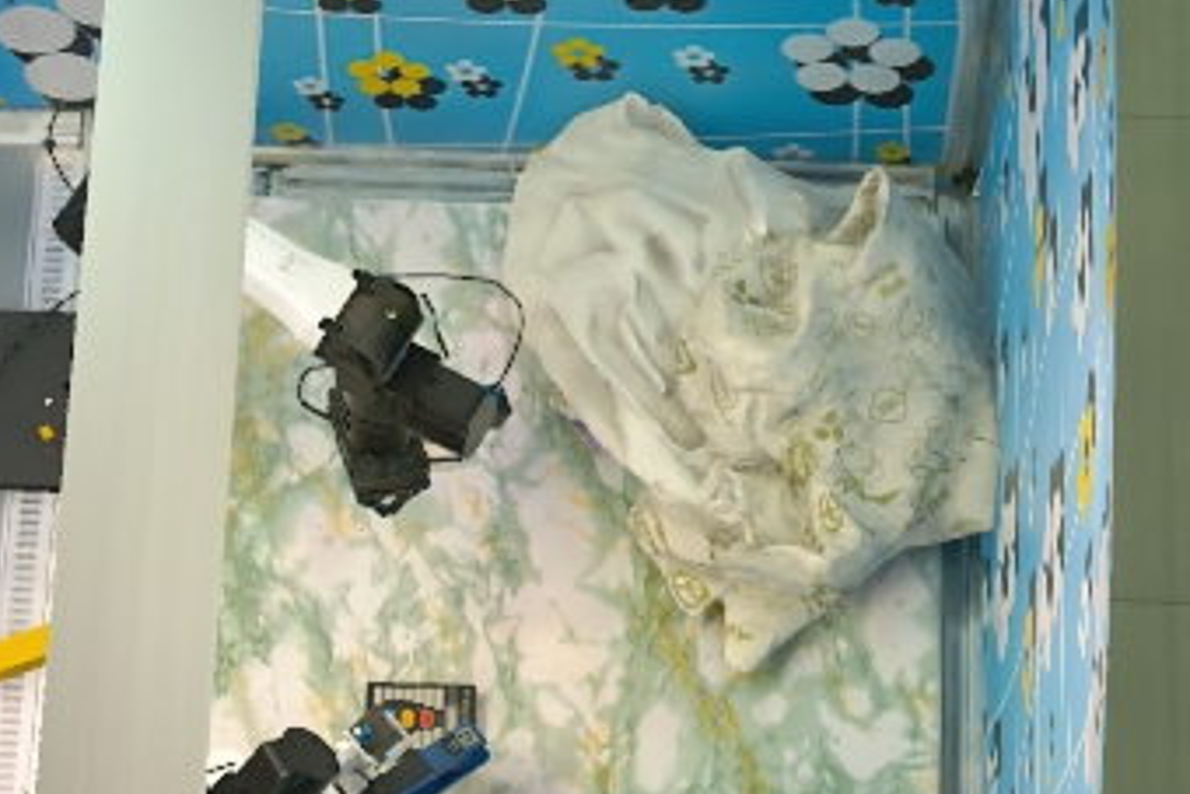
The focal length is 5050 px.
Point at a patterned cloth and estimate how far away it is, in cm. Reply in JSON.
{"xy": [887, 417], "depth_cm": 443.3}
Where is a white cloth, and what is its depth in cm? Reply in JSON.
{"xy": [621, 278], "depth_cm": 449.6}
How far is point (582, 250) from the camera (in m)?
4.546
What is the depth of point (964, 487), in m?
4.440
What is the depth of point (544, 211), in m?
4.610
